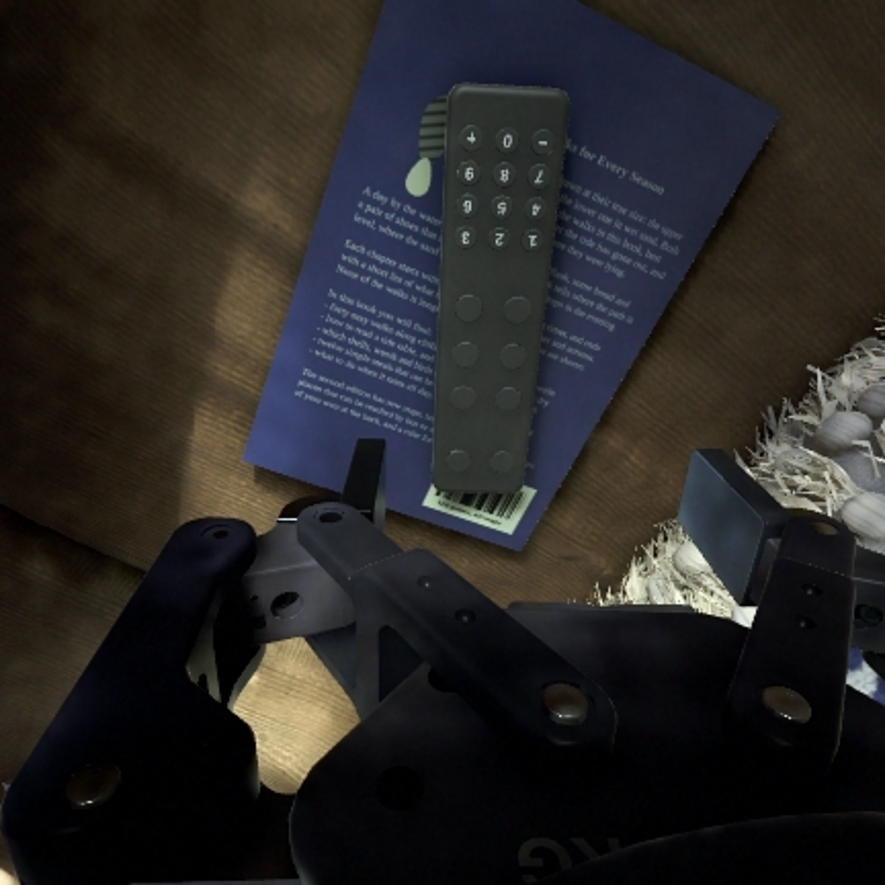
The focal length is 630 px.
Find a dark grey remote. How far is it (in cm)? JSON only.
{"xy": [482, 404], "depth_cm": 28.0}
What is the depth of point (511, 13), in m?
0.226
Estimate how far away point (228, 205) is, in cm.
26.0
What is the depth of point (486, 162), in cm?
23.3
